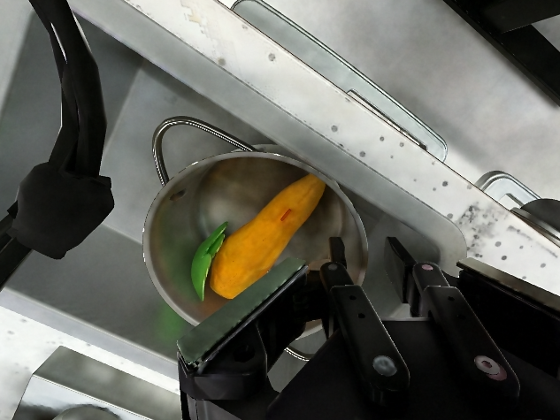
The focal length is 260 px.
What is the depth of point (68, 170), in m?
0.064
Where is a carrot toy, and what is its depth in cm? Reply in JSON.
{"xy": [256, 240], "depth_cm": 17.5}
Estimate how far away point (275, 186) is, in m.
0.202
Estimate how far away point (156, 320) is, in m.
0.180
